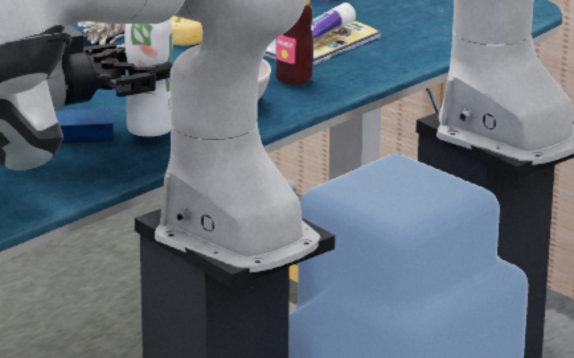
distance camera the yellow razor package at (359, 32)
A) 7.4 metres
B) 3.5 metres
B
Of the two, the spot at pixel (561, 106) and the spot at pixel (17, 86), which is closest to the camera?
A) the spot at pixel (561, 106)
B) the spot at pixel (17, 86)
B
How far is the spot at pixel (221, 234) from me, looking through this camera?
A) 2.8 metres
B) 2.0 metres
A
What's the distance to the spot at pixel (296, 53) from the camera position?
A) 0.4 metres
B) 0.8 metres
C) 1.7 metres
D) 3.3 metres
D
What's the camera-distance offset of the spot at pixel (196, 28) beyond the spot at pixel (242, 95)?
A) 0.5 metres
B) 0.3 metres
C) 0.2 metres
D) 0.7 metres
D
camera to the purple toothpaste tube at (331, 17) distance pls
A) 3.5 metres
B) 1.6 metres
A
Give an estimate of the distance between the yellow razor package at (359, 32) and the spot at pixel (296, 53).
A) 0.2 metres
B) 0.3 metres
A
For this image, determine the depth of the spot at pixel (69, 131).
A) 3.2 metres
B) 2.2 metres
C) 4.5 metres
A
